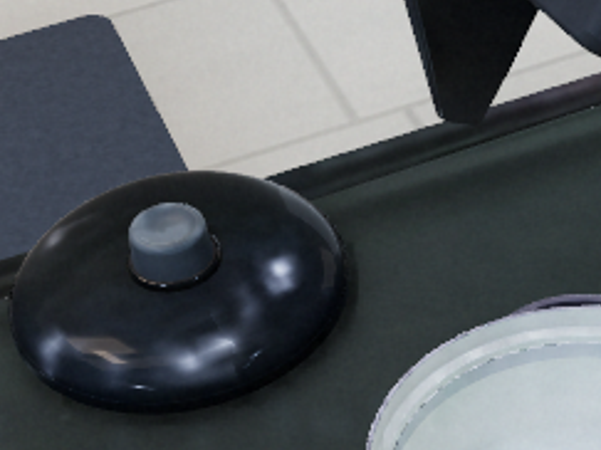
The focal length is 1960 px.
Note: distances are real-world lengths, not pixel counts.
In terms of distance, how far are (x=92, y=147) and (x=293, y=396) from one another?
1.398 m

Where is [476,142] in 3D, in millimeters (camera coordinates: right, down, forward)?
(65, -31, 727)

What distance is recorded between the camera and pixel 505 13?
1.393ft

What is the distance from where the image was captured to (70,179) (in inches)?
77.78

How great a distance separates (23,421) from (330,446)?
10.3 cm

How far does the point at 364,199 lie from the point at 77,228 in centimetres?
10.3

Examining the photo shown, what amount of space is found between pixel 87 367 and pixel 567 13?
37.5 cm

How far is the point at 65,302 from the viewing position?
0.662 metres

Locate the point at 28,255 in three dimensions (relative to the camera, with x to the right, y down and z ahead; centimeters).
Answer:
(-9.5, 1.1, 69.0)

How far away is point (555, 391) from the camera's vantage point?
58.2 centimetres

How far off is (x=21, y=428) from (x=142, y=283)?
0.063 meters

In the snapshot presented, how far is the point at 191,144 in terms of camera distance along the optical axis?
2.002 meters

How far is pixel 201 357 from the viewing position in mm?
635

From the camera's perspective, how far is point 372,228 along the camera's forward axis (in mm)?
695

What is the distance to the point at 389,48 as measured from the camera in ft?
6.857

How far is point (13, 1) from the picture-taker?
2246mm

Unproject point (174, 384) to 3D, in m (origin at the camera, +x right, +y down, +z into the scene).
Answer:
(-0.040, 0.051, 0.631)
